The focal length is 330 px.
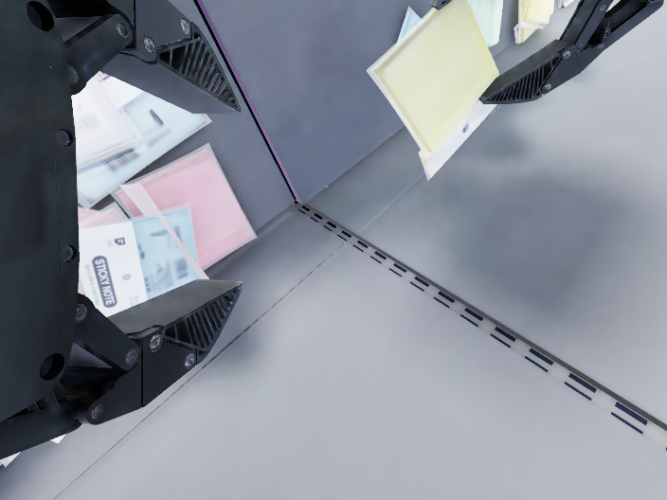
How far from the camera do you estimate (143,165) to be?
0.264 meters

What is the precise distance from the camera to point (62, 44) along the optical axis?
0.069 m

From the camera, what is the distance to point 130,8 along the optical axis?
0.327 feet

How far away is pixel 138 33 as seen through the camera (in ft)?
0.340

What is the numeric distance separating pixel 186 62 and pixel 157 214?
167 mm

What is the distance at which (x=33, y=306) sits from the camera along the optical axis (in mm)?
70

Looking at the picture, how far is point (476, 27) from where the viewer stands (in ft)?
0.784

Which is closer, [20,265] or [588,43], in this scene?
[20,265]

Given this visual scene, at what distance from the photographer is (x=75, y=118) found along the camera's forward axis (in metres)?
0.220

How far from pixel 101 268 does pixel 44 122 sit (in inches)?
8.80

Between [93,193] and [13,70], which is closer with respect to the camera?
[13,70]

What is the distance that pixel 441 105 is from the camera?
24.2cm

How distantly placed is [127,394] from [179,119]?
8.47 inches

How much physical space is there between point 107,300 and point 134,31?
0.227 m

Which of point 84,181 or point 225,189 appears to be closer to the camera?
point 84,181

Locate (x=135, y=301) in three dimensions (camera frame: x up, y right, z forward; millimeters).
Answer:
(-35, -152, 286)

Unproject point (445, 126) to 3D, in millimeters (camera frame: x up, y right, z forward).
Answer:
(102, 93, 248)
